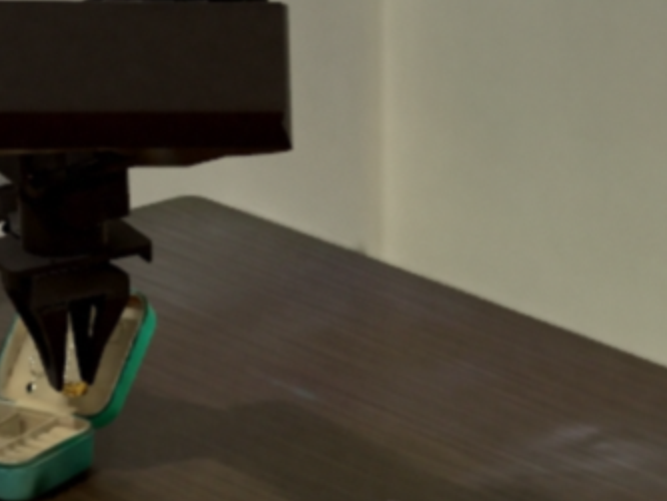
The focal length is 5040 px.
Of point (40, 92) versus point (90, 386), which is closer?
point (40, 92)

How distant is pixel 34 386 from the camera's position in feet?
11.151

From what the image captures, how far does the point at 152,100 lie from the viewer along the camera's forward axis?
291.1 centimetres

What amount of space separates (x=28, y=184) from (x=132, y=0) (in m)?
0.355

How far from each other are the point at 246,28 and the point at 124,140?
3.82 inches

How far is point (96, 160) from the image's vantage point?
3.123 metres

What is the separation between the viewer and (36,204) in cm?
326.3

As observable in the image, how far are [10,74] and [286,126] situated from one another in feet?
0.572

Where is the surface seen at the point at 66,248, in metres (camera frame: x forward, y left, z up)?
(3.270, 0.173, 0.001)

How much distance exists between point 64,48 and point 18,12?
3.4cm

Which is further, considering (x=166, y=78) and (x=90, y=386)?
(x=90, y=386)

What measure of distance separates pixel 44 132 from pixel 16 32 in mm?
61

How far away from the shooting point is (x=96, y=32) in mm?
2901

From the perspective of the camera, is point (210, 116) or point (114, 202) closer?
point (210, 116)

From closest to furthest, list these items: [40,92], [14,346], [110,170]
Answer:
1. [40,92]
2. [110,170]
3. [14,346]

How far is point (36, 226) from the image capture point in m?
3.269

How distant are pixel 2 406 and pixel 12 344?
0.164 ft

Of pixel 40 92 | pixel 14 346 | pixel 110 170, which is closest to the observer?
pixel 40 92

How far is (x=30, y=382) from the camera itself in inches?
133.93

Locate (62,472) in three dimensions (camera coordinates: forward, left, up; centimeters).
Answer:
(331.5, 17.8, -14.6)

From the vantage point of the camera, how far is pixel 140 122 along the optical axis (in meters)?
2.915

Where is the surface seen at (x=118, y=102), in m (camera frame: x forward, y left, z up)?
(2.903, 0.124, 0.085)

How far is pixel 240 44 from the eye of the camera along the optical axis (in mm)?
2932
